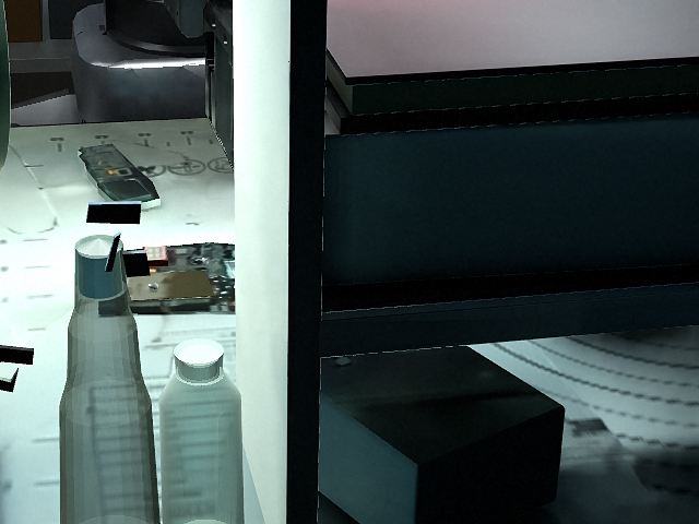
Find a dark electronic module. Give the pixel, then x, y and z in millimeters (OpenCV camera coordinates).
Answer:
(110, 179), at (-105, -36, 722)

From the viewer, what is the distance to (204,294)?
62.9cm

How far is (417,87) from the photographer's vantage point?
421mm

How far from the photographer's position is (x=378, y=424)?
19.09 inches

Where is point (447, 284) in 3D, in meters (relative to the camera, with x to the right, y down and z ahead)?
(0.027, 0.006, 0.447)

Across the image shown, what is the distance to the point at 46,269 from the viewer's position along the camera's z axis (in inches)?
25.71

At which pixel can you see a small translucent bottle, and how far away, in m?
(203, 438), 0.464 m

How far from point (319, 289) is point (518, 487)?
0.108 meters

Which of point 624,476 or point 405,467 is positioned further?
point 624,476

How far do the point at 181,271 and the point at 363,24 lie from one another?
21.8 centimetres

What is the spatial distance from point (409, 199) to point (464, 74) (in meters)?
0.037

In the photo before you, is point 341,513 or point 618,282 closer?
point 618,282

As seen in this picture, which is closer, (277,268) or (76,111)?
(277,268)

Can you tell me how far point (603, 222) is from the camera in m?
0.448

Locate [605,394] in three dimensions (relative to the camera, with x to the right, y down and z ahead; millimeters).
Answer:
(90, 47, 577)

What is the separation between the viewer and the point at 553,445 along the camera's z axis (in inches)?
19.65

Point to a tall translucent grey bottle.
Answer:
(111,393)

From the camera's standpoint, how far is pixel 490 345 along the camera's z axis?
607 mm

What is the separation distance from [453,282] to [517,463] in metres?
0.073

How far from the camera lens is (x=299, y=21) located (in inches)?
15.56
